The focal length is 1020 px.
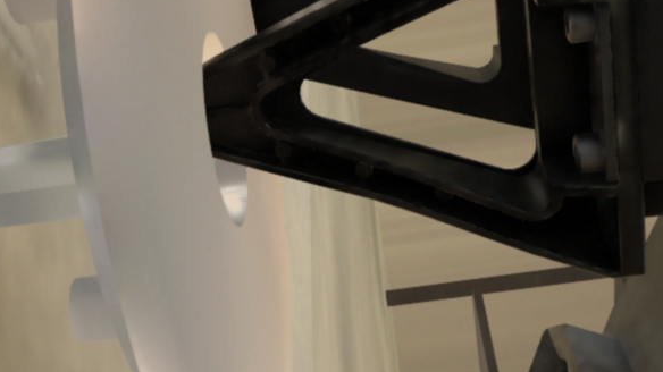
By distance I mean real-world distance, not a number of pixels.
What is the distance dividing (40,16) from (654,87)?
0.095 meters

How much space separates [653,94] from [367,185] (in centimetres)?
4.9

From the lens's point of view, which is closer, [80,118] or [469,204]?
[80,118]

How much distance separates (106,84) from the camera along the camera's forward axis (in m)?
0.106

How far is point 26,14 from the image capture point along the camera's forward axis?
160 millimetres

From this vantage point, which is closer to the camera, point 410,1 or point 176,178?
point 176,178

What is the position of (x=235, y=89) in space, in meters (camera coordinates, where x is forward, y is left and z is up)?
(0.174, 0.016, 0.016)

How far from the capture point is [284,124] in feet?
0.570

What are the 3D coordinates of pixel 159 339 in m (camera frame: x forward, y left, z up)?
(0.111, 0.019, -0.017)

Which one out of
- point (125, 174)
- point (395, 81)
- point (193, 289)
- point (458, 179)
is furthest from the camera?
point (395, 81)

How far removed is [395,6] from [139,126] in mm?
65

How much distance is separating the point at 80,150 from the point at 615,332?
0.484ft

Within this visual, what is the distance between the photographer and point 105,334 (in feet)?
0.556

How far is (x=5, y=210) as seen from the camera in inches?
5.39

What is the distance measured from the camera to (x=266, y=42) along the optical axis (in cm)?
16.4

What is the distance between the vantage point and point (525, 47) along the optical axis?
0.723ft

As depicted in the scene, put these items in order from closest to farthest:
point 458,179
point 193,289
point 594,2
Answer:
1. point 193,289
2. point 594,2
3. point 458,179

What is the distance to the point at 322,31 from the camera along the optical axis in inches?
6.62

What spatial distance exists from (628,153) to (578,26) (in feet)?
0.068

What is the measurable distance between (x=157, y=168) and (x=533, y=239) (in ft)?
0.242

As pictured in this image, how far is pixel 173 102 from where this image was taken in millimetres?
129

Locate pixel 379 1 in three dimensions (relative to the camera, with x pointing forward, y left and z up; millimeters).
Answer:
(166, -8, 30)

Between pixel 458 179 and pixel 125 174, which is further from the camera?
pixel 458 179
